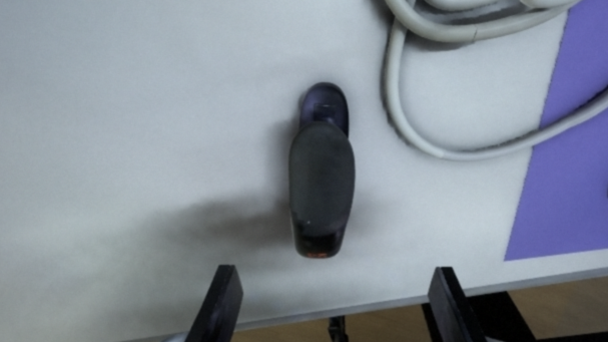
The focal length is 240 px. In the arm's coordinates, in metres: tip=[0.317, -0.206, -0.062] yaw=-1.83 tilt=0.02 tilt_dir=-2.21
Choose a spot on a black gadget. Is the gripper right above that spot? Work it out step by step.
Black gadget: at (314, 175)
Where the gripper would land: (334, 212)
Gap right in the picture ≈ -0.011 m
Gap up in the picture ≈ 0.029 m
Picture right, in the arm's axes = (cos(yaw), sin(yaw)) = (cos(-1.83), sin(-1.83)) = (-0.256, -0.967)
Picture up, in the arm's axes = (-sin(yaw), cos(yaw)) = (0.967, -0.256)
Move = gap right * picture right + gap up * picture up = -0.011 * (-0.256, -0.967) + 0.029 * (0.967, -0.256) = (0.031, 0.003) m
Target = tip + move = (0.317, -0.206) + (0.031, 0.003) = (0.348, -0.203) m
Length of the move = sqrt(0.031^2 + 0.003^2) = 0.031 m
Lined up (within 0.02 m)? 0.031 >= 0.02, so no
